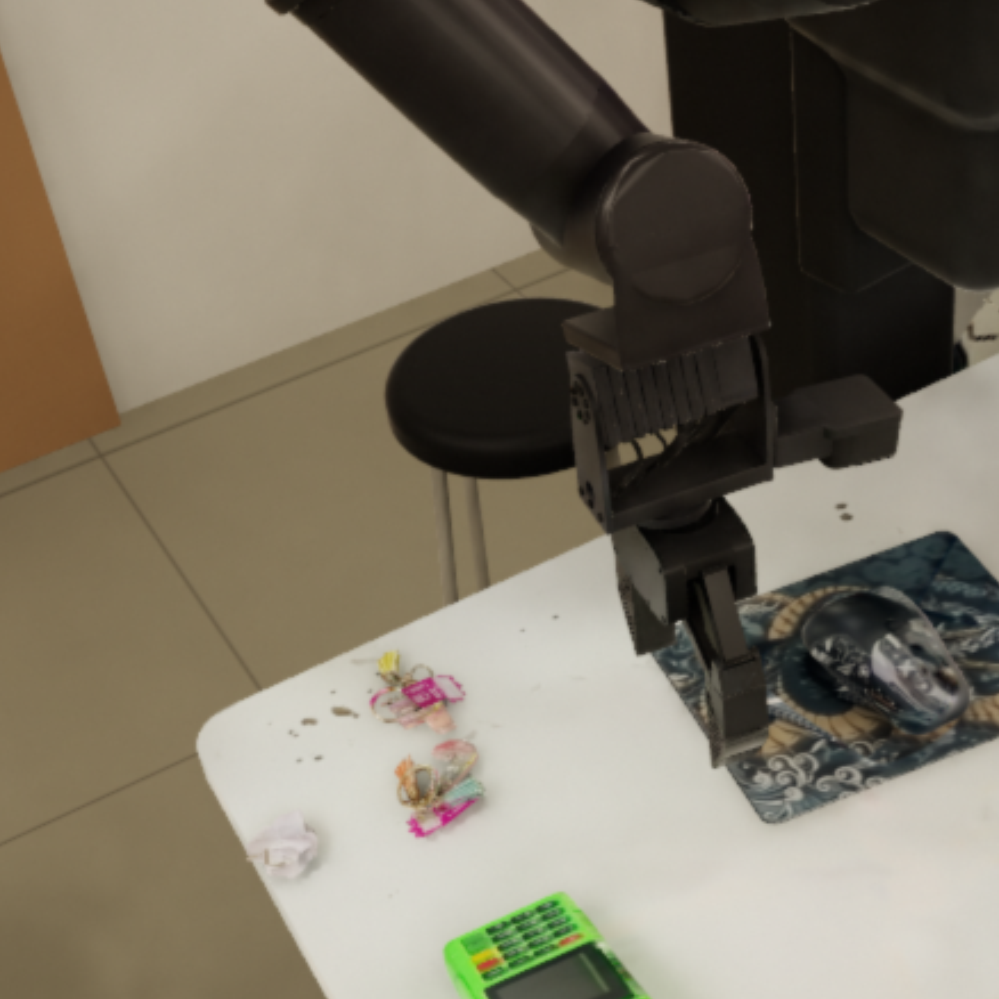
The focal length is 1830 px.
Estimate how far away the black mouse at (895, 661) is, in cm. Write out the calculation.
True span ≈ 11.0 cm
Edges: (834, 601), (954, 720)
Apparent span = √((954 - 834)² + (720 - 601)²) = 169 px
Depth = focal length · true span / apparent span = 1830 · 11.0 / 169 = 119.1 cm
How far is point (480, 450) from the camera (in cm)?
189.4
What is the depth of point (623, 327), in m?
0.85
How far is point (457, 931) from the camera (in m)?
1.04
